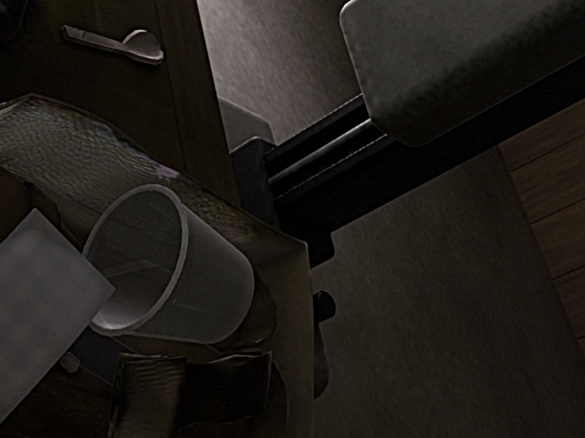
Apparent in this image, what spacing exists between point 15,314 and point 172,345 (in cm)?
11.7

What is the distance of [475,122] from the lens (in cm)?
90.7

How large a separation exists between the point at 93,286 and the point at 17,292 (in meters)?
0.044

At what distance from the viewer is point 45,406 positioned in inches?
17.74

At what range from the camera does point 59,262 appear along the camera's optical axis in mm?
429

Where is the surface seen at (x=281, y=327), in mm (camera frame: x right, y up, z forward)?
(-8, -79, 589)

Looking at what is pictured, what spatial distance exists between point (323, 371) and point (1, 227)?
731 mm

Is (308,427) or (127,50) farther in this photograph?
(127,50)

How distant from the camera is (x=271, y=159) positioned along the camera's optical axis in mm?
1041

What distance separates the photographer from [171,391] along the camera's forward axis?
449 mm

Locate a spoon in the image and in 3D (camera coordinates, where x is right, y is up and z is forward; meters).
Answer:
[131,45], at (-0.134, 0.144, 0.662)

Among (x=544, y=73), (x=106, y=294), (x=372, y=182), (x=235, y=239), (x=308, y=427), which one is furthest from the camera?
(x=372, y=182)

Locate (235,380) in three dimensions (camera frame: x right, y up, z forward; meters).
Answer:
(-0.034, -0.097, 0.487)

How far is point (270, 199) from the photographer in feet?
3.385

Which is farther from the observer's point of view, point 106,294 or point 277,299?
point 277,299

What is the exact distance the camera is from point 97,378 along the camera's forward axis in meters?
0.448

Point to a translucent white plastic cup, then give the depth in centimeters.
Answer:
(208, 281), 44.2 centimeters

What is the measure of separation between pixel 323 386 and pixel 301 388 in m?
0.570

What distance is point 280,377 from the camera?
1.722 ft
